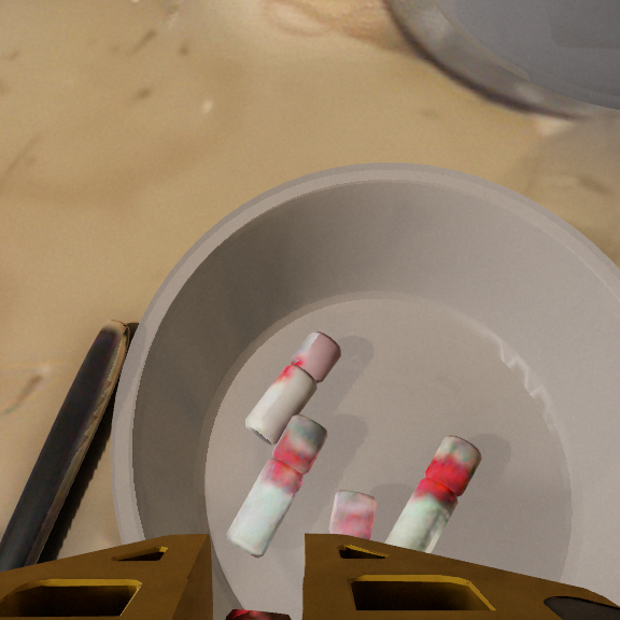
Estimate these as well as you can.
Question: Where's the slim black stick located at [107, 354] relative to the claw, left or right?
A. right
B. left
Answer: B

Question: From the tips of the fingers, how far forward along the approach axis is the slim black stick?
A. 50 mm
B. 33 mm
C. 76 mm
Answer: C

